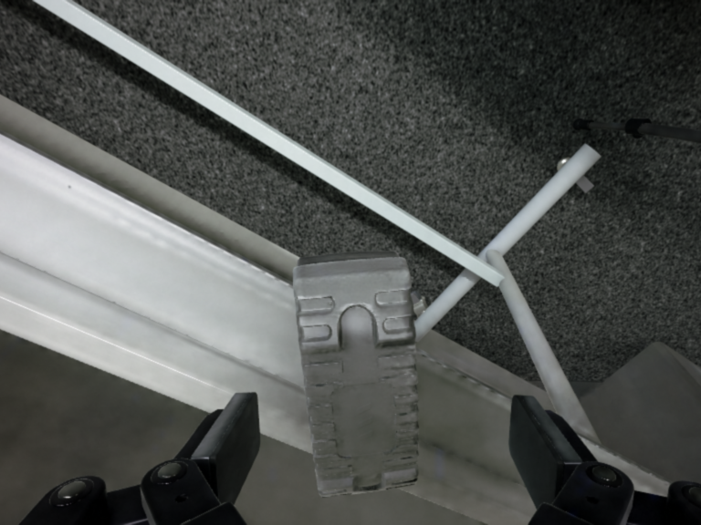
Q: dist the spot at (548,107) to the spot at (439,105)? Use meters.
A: 0.213
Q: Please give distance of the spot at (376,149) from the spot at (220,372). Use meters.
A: 0.687
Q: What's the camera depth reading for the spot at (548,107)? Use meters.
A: 0.806
